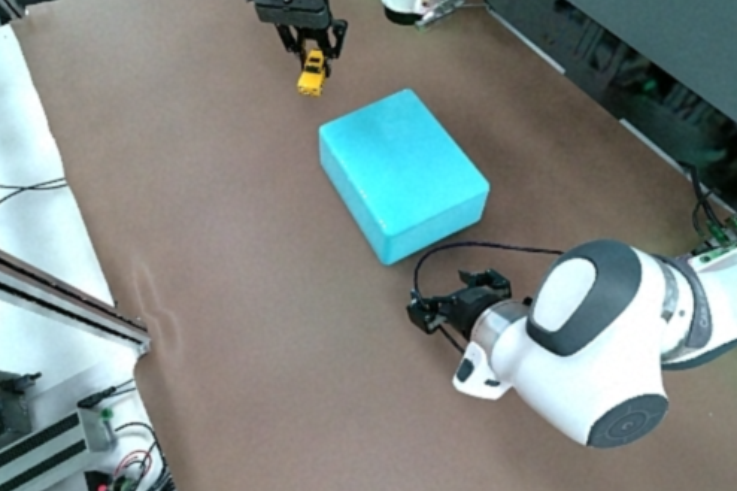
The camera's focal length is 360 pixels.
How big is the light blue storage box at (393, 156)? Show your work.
Actual size ≈ 32.4 cm
Opposite edges: (363, 107), (443, 236)
Size in pixels = sqrt((443 - 363)^2 + (236 - 107)^2) = 152 px
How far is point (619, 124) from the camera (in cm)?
83.9
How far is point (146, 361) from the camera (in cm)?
69.8
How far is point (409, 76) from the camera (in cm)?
93.5
